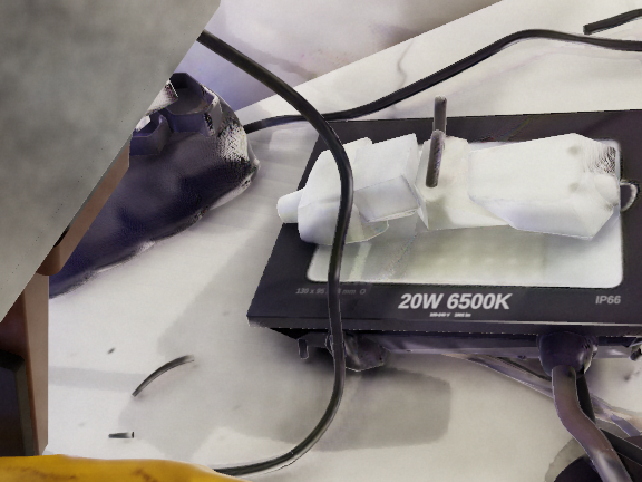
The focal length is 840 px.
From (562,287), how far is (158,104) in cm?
14.9

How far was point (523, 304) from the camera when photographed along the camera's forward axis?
0.224m

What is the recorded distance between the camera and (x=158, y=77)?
130mm

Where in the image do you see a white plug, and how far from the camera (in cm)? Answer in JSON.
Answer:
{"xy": [512, 182], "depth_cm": 23.7}

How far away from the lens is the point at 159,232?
303 mm

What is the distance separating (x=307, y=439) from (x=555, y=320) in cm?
7.4

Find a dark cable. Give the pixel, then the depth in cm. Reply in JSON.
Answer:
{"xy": [572, 411], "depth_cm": 20.4}

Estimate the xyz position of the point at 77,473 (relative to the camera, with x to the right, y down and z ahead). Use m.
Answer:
(-0.041, 0.039, 0.142)

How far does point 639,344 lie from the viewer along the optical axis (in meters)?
0.224

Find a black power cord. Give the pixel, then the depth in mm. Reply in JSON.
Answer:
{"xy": [295, 99], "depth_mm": 233}

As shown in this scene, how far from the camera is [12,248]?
0.096 metres

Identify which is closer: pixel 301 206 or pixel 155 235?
pixel 301 206

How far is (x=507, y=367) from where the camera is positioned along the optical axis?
24.1cm

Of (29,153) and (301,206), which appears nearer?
(29,153)

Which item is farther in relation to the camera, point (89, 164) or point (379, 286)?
point (379, 286)

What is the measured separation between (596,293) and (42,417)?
0.141 metres

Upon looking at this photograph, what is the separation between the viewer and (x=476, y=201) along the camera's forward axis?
23.7cm

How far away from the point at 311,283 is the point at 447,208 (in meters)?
0.045

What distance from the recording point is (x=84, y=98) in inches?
4.02

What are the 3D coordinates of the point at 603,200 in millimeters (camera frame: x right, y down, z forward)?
(80, -12, 236)
